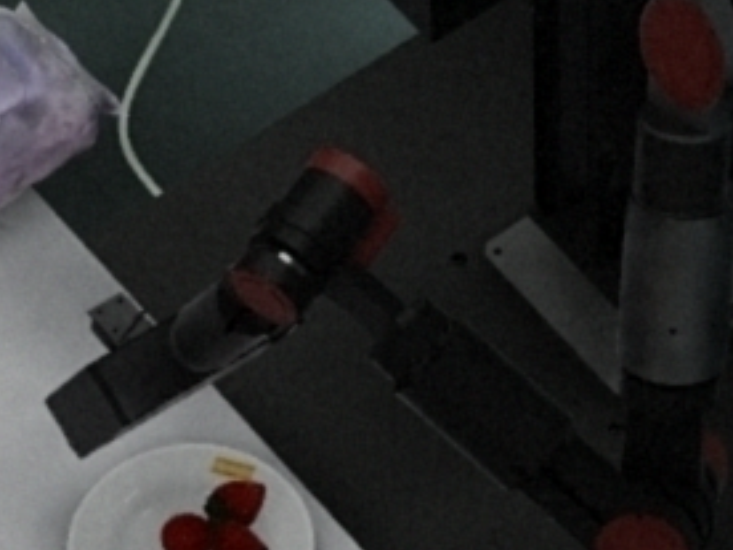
farther item, the spot at pixel (553, 344) vs the spot at pixel (415, 11): the spot at pixel (553, 344)
sensor-to-spot at pixel (588, 107) distance: 4.72 m
sensor-to-spot at pixel (17, 91) distance: 4.34 m
range to the spot at pixel (548, 466): 3.93 m
the spot at pixel (588, 107) ↔ the spot at pixel (553, 535) distance: 0.31 m
